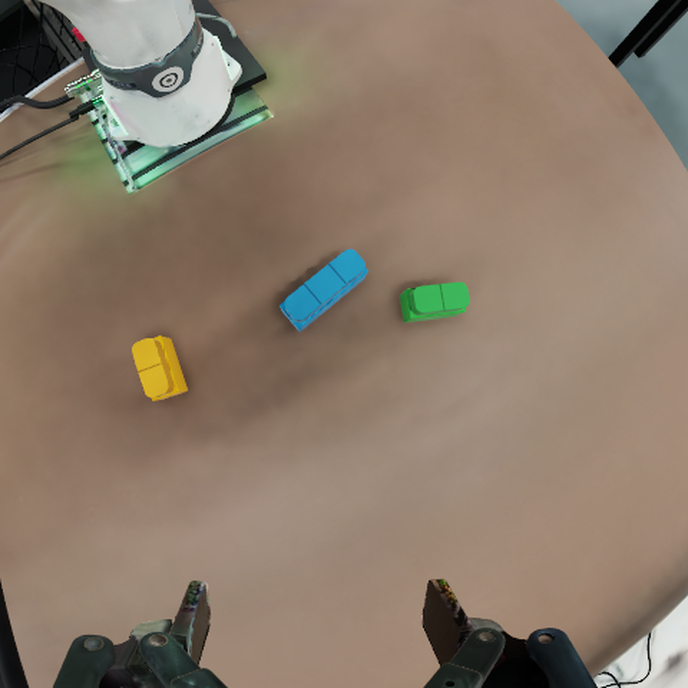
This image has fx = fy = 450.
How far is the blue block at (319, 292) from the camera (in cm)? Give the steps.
Physical span ≈ 9.7 cm
Edges: (288, 319), (362, 258)
Apparent span = √((362 - 288)² + (319 - 258)²) = 96 px
Distance = focal length · physical span / apparent span = 450 · 9.7 / 96 = 45.5 cm
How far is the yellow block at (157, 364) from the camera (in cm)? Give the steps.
Physical span ≈ 6.2 cm
Edges: (148, 338), (168, 396)
Apparent span = √((168 - 148)² + (396 - 338)²) = 61 px
Distance = focal length · physical span / apparent span = 450 · 6.2 / 61 = 45.7 cm
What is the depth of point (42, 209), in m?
0.509
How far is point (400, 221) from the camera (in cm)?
49.7
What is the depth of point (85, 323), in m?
0.496
